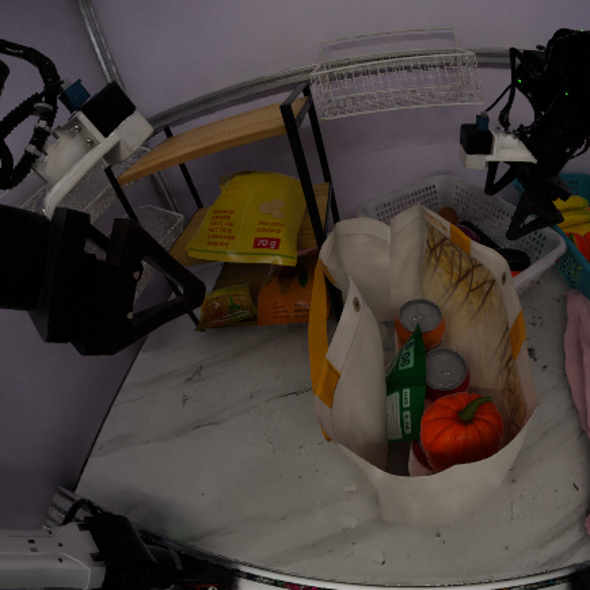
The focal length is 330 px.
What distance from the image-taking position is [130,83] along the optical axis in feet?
1.981

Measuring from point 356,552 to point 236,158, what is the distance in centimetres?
79.2

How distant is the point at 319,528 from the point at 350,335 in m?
0.256

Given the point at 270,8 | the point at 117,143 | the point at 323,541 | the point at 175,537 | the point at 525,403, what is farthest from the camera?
the point at 270,8

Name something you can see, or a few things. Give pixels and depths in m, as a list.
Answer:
- wooden shelf rack (257, 124): 0.393 m
- white cloth bag (486, 335): 0.313 m
- white wire basket (457, 54): 0.342 m
- white plastic basket (442, 195): 0.671 m
- yellow snack bag (250, 210): 0.460 m

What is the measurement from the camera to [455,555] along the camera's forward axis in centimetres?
25.9

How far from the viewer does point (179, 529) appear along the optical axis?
0.360m

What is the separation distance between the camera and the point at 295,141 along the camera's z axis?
358 millimetres

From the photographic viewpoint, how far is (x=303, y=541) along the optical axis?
0.322 m

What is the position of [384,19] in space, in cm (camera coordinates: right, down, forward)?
(16.4, -51.5, 44.4)

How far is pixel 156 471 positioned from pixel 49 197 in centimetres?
46.2

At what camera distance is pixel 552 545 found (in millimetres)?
215

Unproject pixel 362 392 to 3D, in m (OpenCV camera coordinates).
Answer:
(0.063, 0.091, 0.290)

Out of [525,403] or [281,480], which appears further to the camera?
[281,480]

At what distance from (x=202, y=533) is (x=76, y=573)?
8.13 inches

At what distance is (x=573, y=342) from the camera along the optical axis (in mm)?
373

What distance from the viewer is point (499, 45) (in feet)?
1.356

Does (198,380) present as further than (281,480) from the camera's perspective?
Yes
